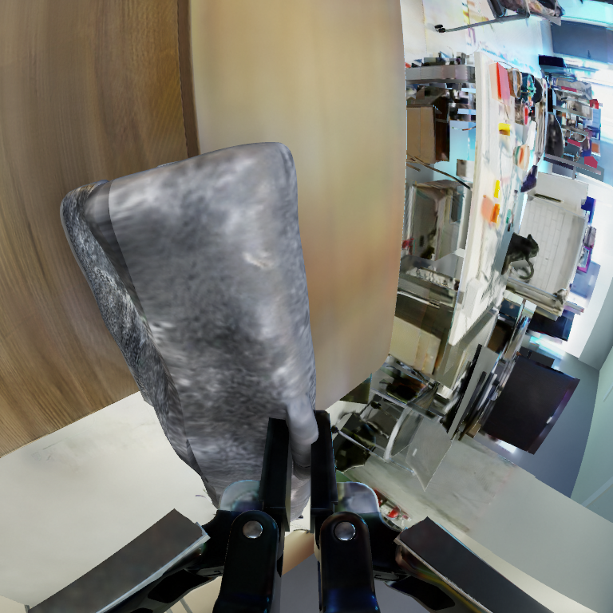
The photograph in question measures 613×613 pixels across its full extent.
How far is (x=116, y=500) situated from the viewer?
3.475 feet

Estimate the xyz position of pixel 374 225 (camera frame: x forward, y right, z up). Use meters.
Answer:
(0.191, 0.045, 0.053)

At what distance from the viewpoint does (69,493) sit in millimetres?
875

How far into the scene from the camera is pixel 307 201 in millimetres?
148

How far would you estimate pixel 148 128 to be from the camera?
18.1cm

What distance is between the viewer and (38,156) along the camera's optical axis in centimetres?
13.4

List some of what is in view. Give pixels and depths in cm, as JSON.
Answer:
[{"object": "gray cloth", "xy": [195, 353], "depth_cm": 8.3}]

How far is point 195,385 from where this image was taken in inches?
3.59

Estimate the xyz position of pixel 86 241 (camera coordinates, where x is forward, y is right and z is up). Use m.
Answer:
(0.135, -0.121, 0.036)

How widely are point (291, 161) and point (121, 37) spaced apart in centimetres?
21.9

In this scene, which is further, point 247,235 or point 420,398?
point 420,398

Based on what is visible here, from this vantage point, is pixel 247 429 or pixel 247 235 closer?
pixel 247 235

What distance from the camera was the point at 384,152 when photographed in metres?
0.17

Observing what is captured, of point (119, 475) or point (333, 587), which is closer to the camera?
point (333, 587)

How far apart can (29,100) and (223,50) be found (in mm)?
162

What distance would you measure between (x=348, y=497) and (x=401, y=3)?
2.00 metres

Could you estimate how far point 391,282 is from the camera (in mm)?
231
